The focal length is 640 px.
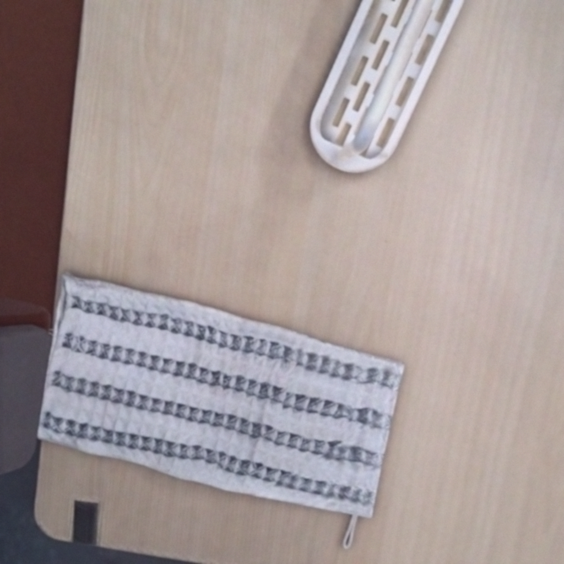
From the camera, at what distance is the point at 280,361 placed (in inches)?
19.61

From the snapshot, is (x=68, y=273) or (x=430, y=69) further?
(x=68, y=273)

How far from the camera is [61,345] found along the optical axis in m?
0.505

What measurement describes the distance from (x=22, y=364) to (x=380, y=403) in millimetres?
432

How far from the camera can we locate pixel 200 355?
1.642ft

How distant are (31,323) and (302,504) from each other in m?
0.458

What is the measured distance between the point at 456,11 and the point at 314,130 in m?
0.129

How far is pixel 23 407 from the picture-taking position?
0.317 feet

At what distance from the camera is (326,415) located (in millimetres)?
503

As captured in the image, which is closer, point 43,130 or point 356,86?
point 356,86

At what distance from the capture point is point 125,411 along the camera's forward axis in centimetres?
51.2

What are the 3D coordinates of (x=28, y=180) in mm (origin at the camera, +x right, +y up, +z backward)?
(-330, 132, -828)

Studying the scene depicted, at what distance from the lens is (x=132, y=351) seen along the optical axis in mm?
505

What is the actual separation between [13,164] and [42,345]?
809 millimetres

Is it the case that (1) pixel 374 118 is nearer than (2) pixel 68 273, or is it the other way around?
(1) pixel 374 118

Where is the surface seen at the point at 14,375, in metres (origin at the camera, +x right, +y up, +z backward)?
(-0.040, -0.014, -0.094)

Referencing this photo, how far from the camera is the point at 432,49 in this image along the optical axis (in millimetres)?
451
